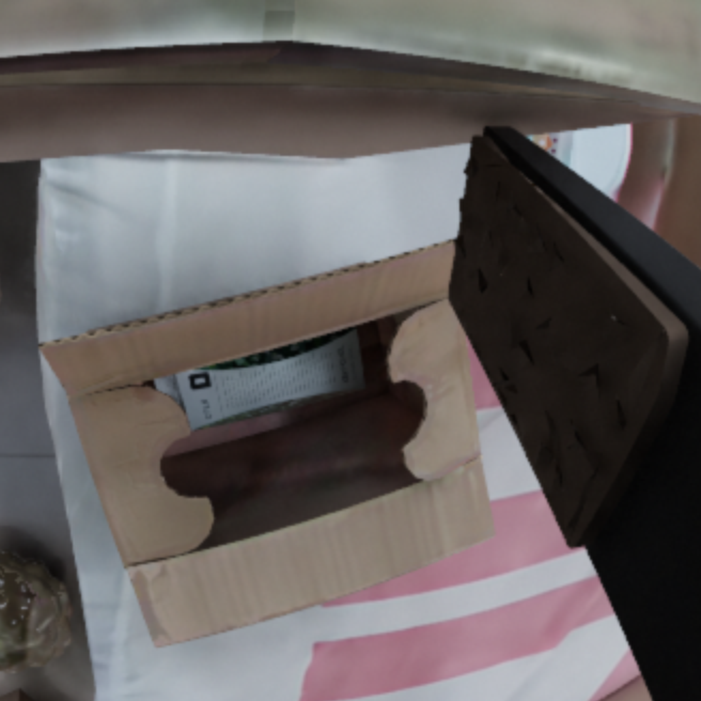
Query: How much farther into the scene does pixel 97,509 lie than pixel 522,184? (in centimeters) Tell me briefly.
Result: My estimate is 38.9 centimetres.
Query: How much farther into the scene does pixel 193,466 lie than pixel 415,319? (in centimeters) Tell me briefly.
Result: My estimate is 10.0 centimetres.
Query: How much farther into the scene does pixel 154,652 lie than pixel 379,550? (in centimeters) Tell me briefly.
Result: My estimate is 14.0 centimetres.
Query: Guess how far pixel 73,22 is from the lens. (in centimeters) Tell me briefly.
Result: 3.1 centimetres from the camera.
